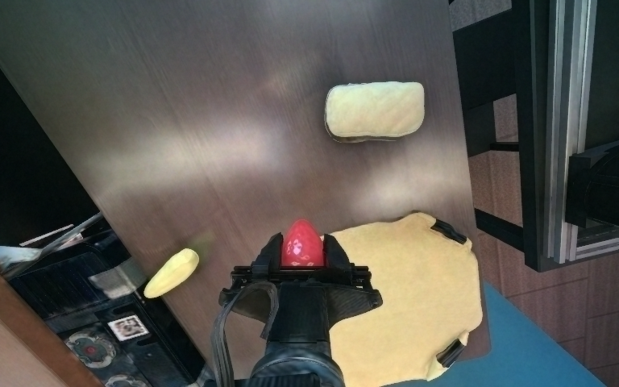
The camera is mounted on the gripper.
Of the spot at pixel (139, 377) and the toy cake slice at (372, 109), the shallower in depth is the toy cake slice at (372, 109).
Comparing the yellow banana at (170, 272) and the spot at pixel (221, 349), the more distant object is the yellow banana at (170, 272).
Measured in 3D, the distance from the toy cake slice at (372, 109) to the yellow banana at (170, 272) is 28.3 centimeters.
